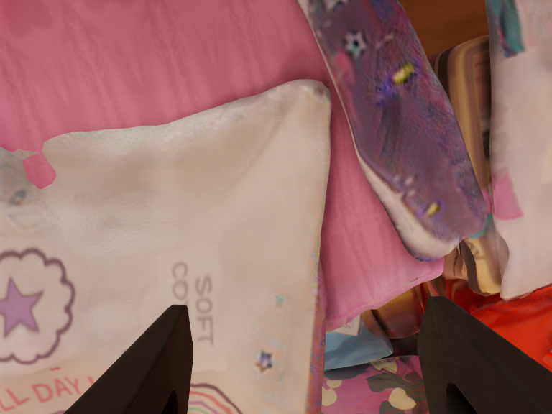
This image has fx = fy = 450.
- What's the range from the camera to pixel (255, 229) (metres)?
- 0.178 metres.
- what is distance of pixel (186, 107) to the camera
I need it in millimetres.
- 176 millimetres.
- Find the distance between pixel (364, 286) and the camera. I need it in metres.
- 0.198 metres.
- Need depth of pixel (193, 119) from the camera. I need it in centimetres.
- 17.5 centimetres.
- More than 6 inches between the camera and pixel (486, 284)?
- Yes.
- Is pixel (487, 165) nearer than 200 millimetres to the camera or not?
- No.
